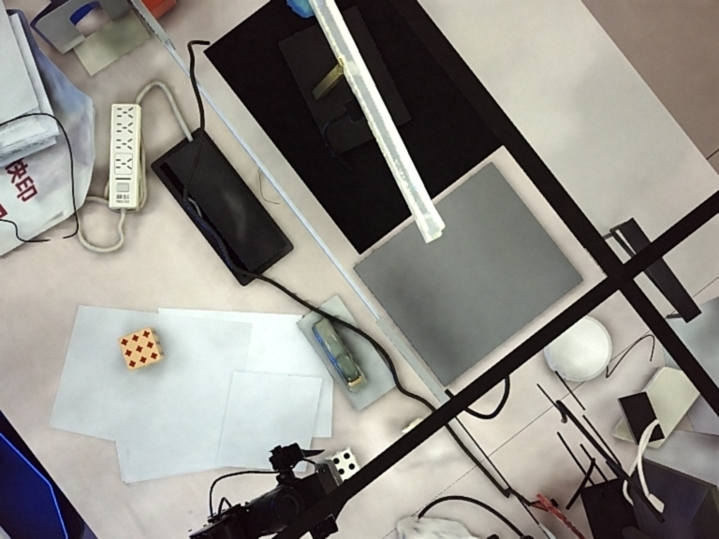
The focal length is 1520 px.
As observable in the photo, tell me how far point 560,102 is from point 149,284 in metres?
0.765

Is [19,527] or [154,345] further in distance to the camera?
[19,527]

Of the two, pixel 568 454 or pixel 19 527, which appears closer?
pixel 568 454

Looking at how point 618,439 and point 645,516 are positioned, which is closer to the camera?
point 645,516

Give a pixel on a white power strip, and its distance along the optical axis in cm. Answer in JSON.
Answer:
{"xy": [130, 177], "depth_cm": 254.7}

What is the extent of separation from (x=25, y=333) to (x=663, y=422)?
3.554 ft

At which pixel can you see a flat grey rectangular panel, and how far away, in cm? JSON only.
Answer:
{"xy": [484, 288], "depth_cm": 257.6}

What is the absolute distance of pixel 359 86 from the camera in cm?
229.9

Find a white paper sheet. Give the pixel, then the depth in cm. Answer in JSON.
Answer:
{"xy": [196, 406], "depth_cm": 257.2}

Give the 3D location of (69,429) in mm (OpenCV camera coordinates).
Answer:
(-489, 269, 2570)

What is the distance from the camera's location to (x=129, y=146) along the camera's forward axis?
2.551 metres

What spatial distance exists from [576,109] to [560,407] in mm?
567

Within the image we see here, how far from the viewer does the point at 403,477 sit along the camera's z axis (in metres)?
2.568

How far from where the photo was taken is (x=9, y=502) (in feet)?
10.394

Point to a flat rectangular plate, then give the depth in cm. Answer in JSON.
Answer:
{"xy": [379, 372], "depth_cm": 257.2}

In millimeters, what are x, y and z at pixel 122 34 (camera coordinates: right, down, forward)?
(-406, -402, 2604)

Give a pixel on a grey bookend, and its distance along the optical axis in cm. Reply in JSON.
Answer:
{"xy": [95, 47], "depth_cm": 260.3}

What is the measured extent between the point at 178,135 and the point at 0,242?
35.0cm

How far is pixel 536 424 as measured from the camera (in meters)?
2.574

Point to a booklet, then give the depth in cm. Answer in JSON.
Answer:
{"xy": [22, 132], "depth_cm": 252.3}

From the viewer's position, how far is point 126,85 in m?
2.602

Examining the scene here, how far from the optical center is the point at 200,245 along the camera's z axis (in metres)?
2.588

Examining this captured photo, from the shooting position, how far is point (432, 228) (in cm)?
219.3
